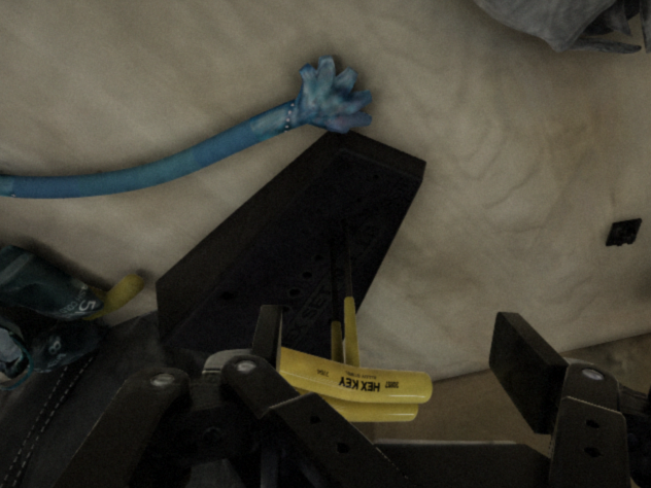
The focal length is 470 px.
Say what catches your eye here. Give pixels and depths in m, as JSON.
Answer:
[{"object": "hex key", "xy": [320, 373], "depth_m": 0.196}, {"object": "long thin blue tube", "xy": [332, 92], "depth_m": 0.204}, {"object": "crumpled dark teal fabric", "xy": [33, 280], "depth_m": 0.310}, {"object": "small black clip", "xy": [627, 232], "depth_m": 0.301}]

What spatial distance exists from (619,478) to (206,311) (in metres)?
0.261

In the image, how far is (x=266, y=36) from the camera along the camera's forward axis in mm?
198

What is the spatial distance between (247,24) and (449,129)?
110 millimetres

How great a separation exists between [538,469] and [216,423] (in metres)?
0.068

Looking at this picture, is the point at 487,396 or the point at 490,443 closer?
the point at 490,443

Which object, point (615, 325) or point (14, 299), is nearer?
point (14, 299)

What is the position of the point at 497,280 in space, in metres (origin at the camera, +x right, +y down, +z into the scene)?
(0.129, 0.028, 0.354)

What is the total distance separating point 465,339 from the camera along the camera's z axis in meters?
0.437

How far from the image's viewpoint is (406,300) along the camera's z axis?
378 millimetres

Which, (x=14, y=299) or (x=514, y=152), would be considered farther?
(x=14, y=299)

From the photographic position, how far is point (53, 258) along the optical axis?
32.9 centimetres

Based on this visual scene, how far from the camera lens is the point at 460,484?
0.273ft

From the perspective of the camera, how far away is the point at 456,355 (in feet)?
1.532

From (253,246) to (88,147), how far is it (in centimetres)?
10.1

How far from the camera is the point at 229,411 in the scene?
108mm

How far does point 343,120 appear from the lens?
21.5cm

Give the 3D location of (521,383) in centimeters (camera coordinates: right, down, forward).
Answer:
(5.8, 4.1, 13.8)
